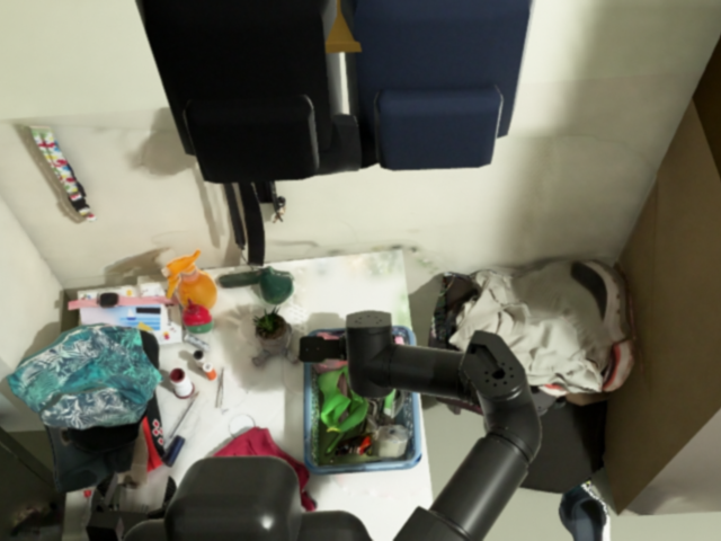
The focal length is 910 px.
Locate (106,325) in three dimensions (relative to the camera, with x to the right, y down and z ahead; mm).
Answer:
(-499, 107, 1792)

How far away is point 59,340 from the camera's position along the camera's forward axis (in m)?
1.769

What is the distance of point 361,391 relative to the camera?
1493 mm

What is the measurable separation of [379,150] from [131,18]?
421mm

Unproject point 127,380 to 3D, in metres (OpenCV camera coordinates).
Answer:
(-0.434, 0.205, 1.700)

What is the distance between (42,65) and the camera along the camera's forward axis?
4.729ft

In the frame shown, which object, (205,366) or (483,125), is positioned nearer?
(483,125)

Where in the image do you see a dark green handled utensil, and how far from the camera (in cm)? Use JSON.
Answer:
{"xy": [273, 286], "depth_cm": 189.9}

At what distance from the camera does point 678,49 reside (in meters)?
1.511

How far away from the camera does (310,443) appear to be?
5.665ft

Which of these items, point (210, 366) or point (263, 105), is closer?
point (263, 105)

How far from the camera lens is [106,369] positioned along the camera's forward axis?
1.730 metres

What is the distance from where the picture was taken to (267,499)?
105.7 cm

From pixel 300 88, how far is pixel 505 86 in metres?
0.288

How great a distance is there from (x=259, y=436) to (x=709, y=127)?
100.0 centimetres

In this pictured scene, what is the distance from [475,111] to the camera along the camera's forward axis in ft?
4.115

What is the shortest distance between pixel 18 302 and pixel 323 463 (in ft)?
2.226

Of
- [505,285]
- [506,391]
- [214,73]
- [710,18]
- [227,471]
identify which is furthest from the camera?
[505,285]
